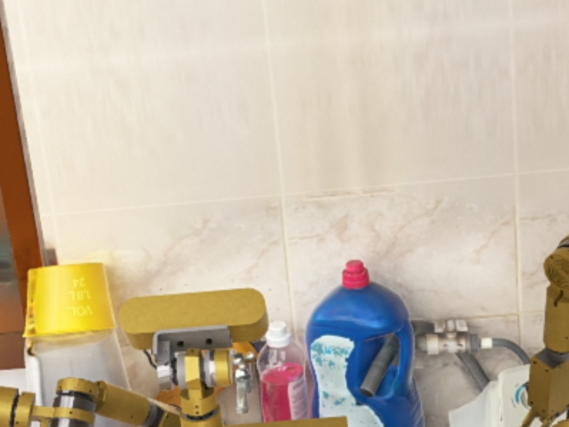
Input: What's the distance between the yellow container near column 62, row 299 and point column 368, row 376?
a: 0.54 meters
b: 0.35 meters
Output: a
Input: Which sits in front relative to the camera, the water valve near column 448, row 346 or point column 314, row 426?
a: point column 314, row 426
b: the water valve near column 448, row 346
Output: a
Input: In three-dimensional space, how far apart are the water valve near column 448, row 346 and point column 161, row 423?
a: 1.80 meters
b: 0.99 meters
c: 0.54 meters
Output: c
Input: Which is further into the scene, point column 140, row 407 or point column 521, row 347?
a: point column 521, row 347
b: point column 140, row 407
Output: a
